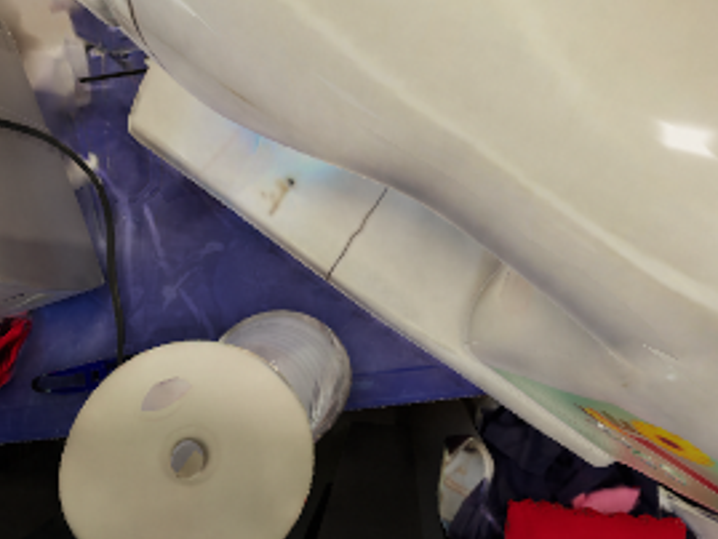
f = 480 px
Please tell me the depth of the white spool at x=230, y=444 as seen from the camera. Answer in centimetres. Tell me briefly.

The camera is 24.7 cm from the white spool at x=230, y=444.

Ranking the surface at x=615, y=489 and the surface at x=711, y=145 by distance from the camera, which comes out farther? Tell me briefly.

The surface at x=615, y=489, I'd say.

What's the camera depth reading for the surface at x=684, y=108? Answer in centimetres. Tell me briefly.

9.9 cm or so.

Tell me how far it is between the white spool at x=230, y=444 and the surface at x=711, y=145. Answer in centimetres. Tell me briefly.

Best guess: 23.3 cm.

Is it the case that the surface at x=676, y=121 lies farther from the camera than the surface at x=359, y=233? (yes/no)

No.

